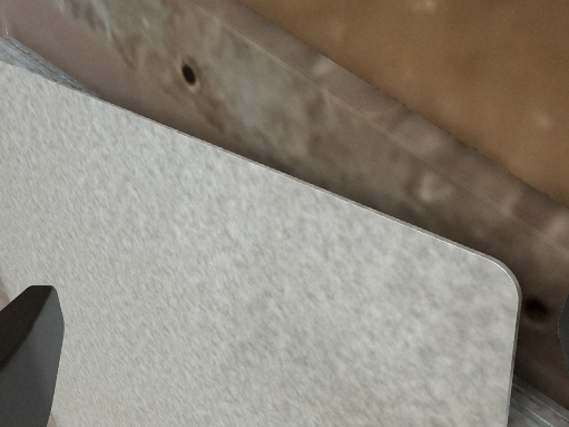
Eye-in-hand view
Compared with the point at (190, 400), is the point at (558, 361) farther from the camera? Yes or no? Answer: no
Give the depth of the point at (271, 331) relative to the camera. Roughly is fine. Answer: 0.18 m
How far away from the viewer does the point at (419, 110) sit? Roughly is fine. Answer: 0.15 m
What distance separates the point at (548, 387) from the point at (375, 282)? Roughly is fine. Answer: 0.04 m
